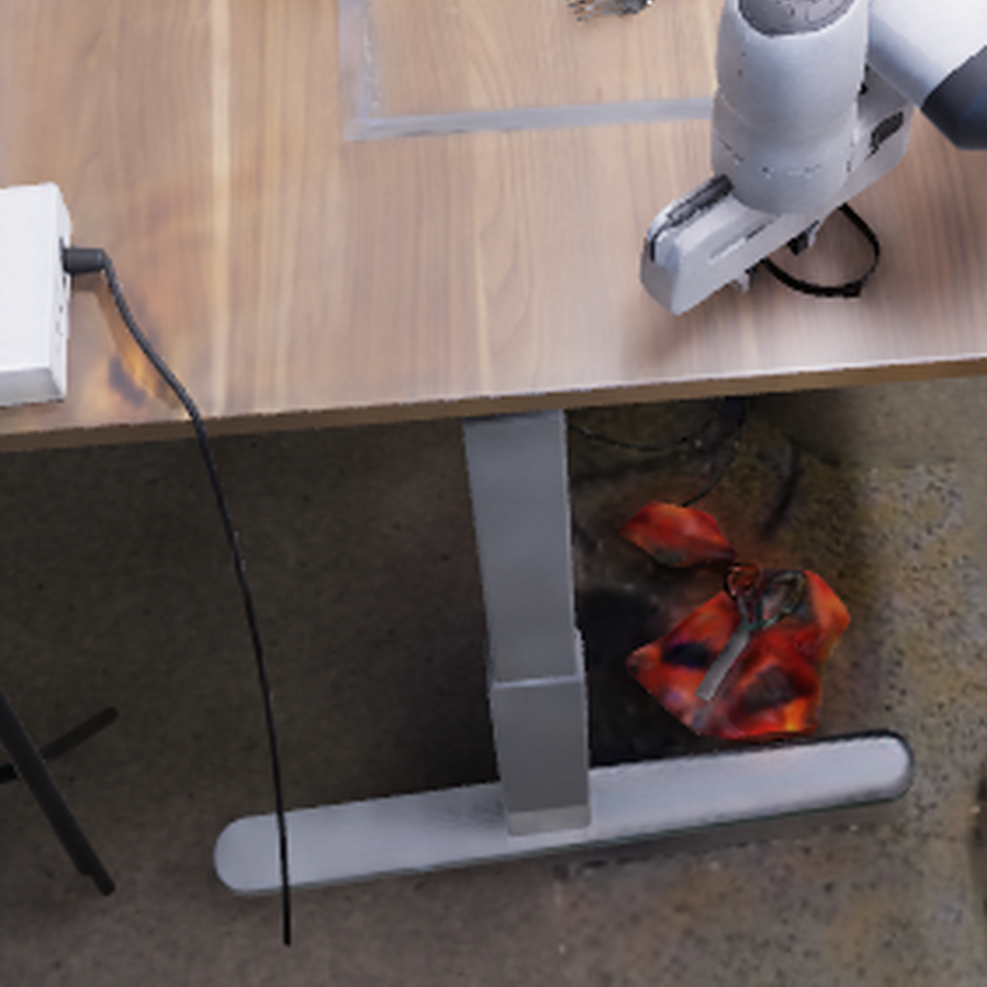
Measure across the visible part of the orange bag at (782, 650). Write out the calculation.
Actual span ≈ 20.3 cm
Edges: (682, 720), (846, 606)
Span in the image = √((846 − 682)² + (720 − 606)²) = 200 px
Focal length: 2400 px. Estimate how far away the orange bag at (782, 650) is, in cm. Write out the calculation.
Distance from the camera = focal length × actual span / span in the image = 2400 × 20.3 / 200 = 243.6 cm
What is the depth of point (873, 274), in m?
1.61
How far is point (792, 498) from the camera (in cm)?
251.1
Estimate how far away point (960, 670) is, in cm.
242.2
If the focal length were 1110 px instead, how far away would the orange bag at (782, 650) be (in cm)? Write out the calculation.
Distance from the camera = focal length × actual span / span in the image = 1110 × 20.3 / 200 = 112.7 cm
